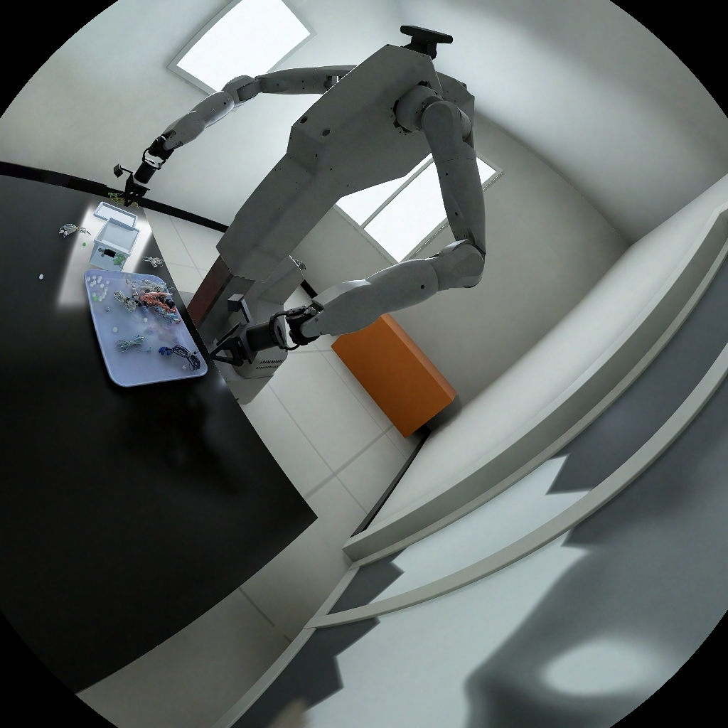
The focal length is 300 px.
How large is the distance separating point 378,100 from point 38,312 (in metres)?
0.94

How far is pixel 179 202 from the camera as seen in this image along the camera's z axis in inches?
76.34

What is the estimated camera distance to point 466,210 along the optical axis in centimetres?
66.2

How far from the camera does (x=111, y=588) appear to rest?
22.3 cm

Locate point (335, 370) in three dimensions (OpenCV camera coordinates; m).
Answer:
(-0.221, 0.052, 2.321)

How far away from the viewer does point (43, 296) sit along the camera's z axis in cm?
37.5

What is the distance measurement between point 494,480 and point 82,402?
1099 millimetres

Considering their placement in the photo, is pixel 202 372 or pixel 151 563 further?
pixel 202 372

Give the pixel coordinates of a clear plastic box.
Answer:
(116, 245)

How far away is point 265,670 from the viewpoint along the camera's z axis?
0.52m

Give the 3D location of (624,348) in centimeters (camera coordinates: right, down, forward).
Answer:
(80.5, -4.7, 69.1)

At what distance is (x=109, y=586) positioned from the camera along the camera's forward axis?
0.22 metres

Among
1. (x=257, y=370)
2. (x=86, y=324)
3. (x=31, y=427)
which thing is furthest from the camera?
(x=257, y=370)

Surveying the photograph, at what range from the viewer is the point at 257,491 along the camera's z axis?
556 mm

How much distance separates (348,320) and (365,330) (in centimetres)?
185.5

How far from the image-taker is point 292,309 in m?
0.60

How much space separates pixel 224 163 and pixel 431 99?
6.889 ft

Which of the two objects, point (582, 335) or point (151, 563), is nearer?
point (151, 563)
